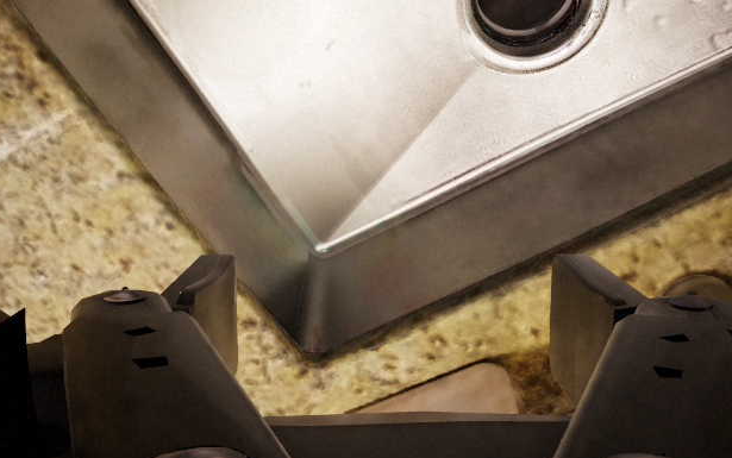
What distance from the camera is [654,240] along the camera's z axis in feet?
1.640

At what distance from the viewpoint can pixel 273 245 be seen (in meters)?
0.621

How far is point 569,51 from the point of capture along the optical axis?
595mm

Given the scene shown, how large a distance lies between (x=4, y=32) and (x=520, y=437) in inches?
17.31

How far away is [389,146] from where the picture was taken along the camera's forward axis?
63.5 centimetres

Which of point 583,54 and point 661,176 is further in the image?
point 583,54

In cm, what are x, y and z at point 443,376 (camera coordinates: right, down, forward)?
(5.6, 10.6, 56.3)

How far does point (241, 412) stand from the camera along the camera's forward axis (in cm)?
5.1

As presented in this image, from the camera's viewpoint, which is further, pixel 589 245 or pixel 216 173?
pixel 216 173

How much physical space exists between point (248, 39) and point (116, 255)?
192mm

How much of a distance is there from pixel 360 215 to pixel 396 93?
114 mm

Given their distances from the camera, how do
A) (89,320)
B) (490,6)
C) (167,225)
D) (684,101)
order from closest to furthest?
(89,320)
(167,225)
(684,101)
(490,6)

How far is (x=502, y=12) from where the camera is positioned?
630mm

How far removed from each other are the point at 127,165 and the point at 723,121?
392 mm

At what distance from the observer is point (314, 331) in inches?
23.71

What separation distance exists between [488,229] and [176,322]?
526mm

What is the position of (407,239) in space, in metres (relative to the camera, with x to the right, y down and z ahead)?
(0.034, 0.009, 0.635)

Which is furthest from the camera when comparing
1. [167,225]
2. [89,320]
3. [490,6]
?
[490,6]

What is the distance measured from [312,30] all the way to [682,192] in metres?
0.286

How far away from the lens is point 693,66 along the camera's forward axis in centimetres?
59.2

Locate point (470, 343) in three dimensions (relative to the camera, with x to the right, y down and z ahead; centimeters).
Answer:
(7.3, 8.0, 54.6)

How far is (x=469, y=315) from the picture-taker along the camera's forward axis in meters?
0.533
